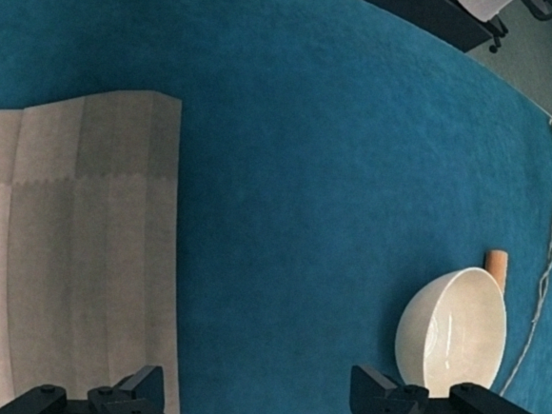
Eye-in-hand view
Does the surface at (298, 304) or the surface at (28, 309) sit farther from the camera? Format: JSON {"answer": "surface at (298, 304)"}
Please verify whether the lens is less than 9 cm from the surface at (179, 209). Format: JSON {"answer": false}
Depth to the surface at (33, 207), please. (in cm) Format: JSON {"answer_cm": 17}
From the surface at (298, 304), how far is the surface at (28, 309) in cm? Format: JSON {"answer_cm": 18}
Depth to the surface at (547, 266), please. (in cm) Format: JSON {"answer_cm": 42}
From this vantage point, how far off is the surface at (64, 331) in cm? Format: JSON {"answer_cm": 15}
